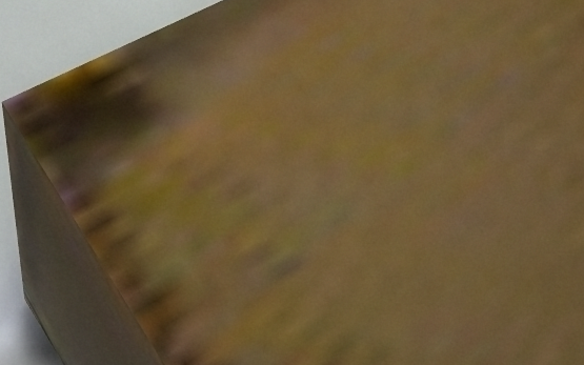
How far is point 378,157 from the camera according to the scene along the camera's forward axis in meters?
0.137

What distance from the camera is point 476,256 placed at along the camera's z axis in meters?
0.134

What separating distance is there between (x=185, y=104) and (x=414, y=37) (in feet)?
0.097

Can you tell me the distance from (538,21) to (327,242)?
41mm

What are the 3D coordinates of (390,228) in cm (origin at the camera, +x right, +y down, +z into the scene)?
(1.1, 0.5, 13.4)

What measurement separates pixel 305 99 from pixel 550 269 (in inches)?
1.35

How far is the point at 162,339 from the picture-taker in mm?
125

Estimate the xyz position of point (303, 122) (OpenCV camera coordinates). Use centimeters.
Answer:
(0.1, -0.7, 13.7)

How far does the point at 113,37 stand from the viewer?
22.4 cm

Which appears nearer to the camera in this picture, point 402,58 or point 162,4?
point 402,58

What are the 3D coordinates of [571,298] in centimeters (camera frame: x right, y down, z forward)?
(3.2, 1.3, 13.4)

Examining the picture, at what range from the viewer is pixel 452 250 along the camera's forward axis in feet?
0.440

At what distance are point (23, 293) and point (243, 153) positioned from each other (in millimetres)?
83

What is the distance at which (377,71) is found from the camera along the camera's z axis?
5.54 inches

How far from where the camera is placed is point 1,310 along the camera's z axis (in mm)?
202

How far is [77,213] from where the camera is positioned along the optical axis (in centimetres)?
12.8

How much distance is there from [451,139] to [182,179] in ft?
0.106

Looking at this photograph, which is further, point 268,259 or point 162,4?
point 162,4

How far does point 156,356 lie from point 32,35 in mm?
112

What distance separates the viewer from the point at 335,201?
13.4 centimetres
